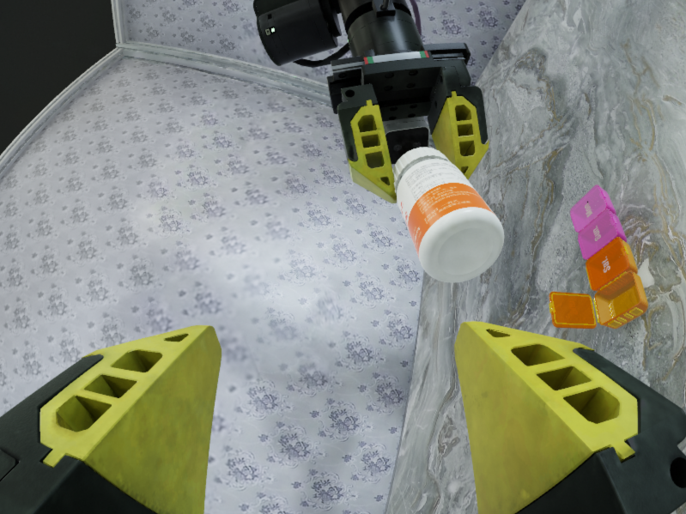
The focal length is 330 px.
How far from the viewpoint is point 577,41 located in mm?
278

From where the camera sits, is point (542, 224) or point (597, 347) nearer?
point (597, 347)

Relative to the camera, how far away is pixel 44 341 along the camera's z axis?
1.226ft

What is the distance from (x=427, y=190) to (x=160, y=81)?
0.89 metres

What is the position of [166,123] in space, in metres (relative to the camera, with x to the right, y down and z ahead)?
(-0.411, -0.308, 0.647)

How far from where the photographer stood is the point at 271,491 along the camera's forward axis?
0.39 meters

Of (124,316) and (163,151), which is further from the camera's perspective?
(163,151)

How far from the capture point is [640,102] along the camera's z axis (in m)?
0.18

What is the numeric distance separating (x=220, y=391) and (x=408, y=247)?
43.6 centimetres

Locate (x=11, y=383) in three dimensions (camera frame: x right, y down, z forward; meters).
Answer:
(-0.545, 0.219, 0.318)

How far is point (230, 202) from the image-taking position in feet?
1.95

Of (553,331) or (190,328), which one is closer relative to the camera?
(190,328)

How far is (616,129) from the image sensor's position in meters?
0.22

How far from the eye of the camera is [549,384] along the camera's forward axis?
62 millimetres

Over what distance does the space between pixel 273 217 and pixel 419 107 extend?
419 mm

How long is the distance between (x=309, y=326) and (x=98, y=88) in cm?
85.0

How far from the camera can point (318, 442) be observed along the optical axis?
0.44 meters
